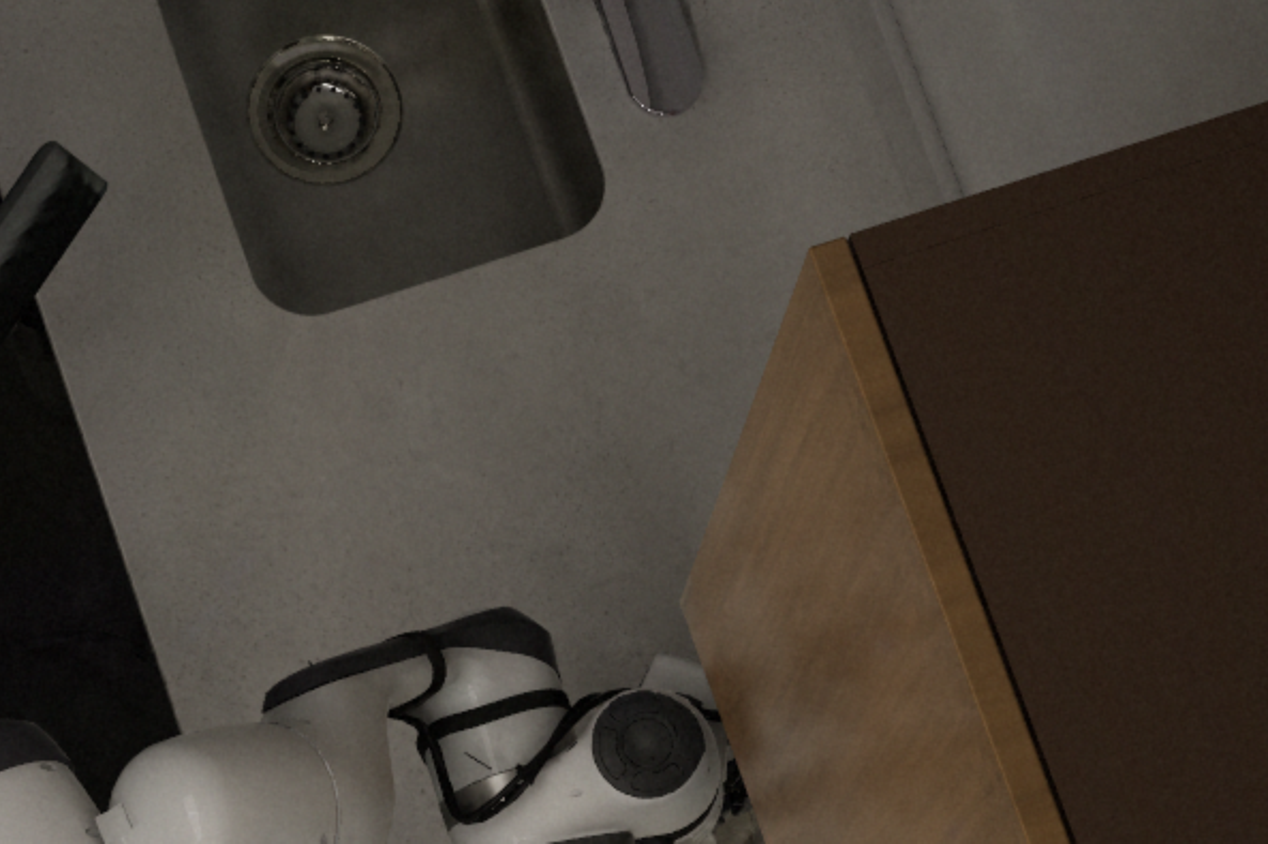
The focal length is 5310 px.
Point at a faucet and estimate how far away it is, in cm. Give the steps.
Location: (646, 37)
Edges: (610, 46), (686, 20)
Span in the image = √((686 - 610)² + (46 - 20)²) = 80 px
True span ≈ 5.8 cm
Depth = focal length · true span / span in the image = 5310 · 5.8 / 80 = 385.0 cm
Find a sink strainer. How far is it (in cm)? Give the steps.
Location: (343, 103)
Edges: (273, 113), (378, 113)
Span in the image = 378 - 273 = 105 px
True span ≈ 7.9 cm
Depth = focal length · true span / span in the image = 5310 · 7.9 / 105 = 399.5 cm
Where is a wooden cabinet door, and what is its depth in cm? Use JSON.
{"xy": [839, 708], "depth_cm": 281.2}
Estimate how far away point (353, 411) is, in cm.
377.5
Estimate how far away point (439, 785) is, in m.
3.342
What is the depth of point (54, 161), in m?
3.390
